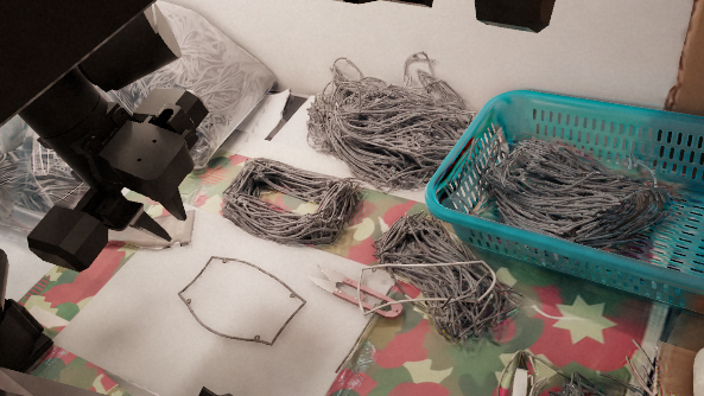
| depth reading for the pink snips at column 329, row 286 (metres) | 0.653 |
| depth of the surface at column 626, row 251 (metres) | 0.609 |
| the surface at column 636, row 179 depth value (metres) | 0.666 |
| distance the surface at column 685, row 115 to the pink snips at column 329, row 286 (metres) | 0.389 |
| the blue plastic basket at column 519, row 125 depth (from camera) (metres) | 0.729 |
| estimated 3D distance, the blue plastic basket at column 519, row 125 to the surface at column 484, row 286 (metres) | 0.215 |
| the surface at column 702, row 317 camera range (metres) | 0.550 |
